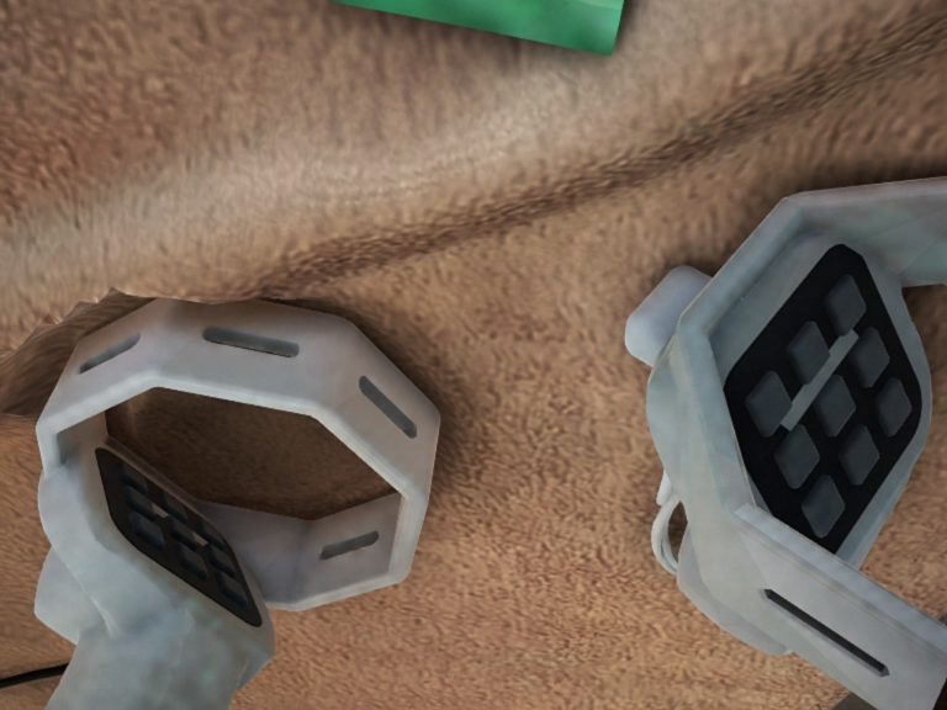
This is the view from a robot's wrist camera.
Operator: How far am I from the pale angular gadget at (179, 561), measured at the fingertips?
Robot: 16.6 cm
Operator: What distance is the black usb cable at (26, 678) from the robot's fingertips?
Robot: 33.8 cm
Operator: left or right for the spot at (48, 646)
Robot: Left
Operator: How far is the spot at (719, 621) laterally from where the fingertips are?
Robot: Right: 6.7 cm
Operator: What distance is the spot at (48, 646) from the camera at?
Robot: 35.2 cm
